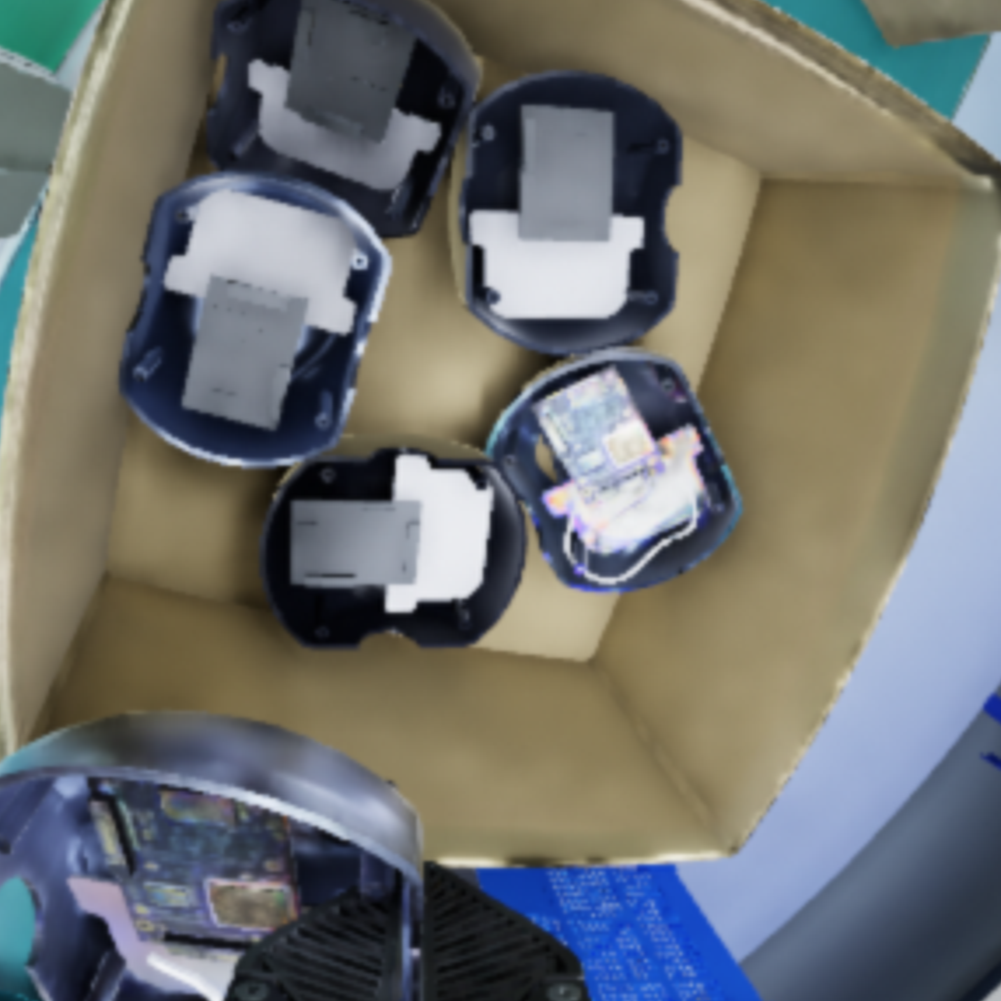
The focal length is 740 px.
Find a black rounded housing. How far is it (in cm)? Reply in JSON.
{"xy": [526, 250], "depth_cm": 29.6}
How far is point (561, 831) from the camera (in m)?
0.25
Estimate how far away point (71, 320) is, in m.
0.18
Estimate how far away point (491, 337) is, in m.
0.33
